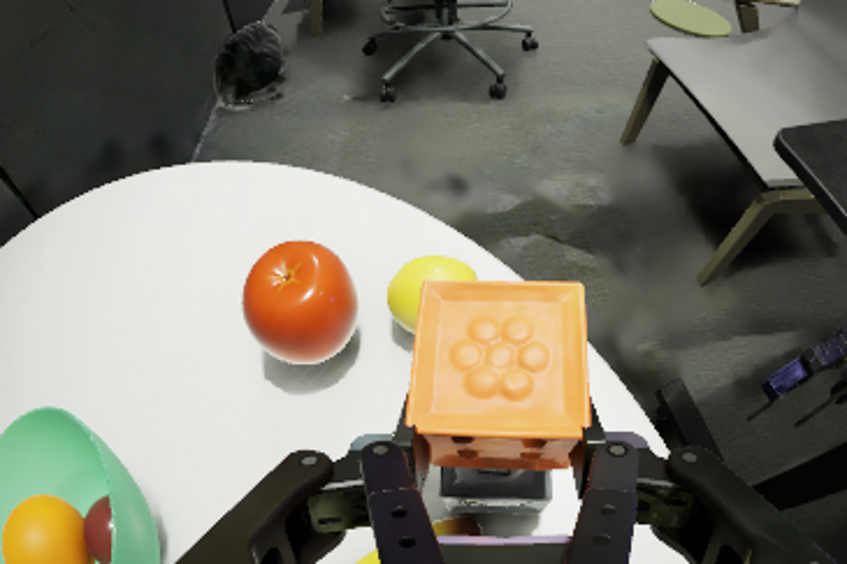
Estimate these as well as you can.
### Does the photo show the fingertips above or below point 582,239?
below

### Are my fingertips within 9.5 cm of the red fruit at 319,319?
no

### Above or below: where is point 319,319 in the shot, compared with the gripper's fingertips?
above

